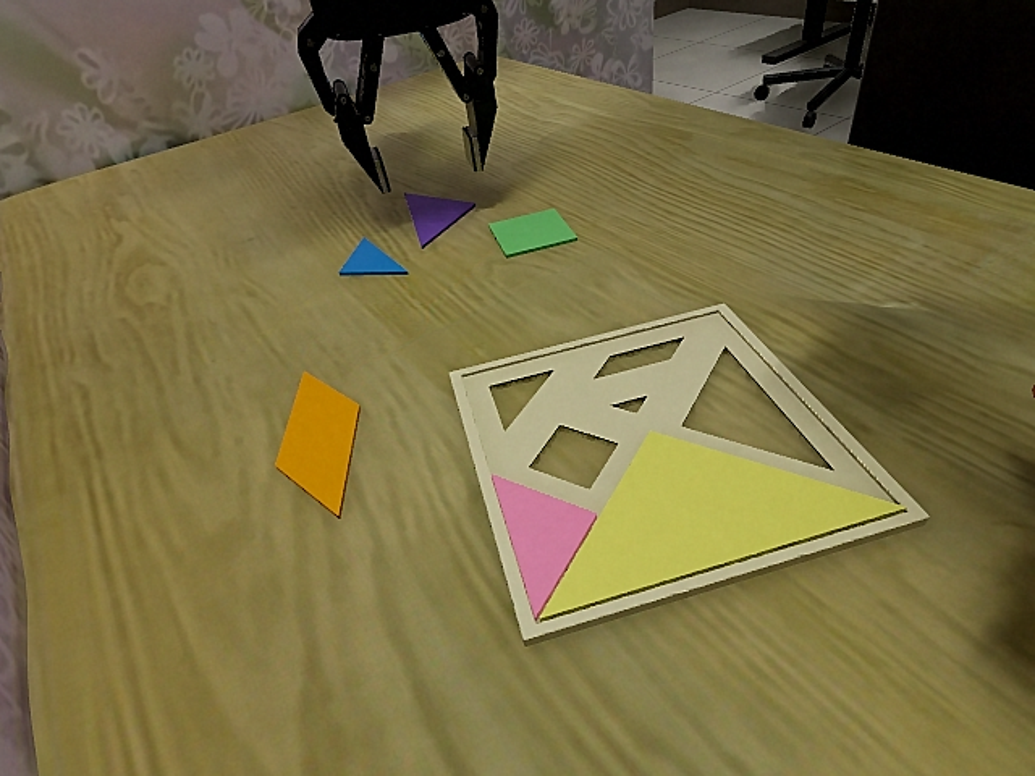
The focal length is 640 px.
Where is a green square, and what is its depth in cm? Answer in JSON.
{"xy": [540, 225], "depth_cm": 38.4}
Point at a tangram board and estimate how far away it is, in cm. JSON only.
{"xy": [673, 400], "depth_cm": 25.5}
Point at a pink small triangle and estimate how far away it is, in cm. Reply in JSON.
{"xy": [532, 522], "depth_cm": 21.5}
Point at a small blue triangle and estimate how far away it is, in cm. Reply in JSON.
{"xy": [369, 254], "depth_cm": 38.2}
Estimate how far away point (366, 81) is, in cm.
35.1
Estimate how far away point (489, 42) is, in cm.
36.2
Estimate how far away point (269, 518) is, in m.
0.24
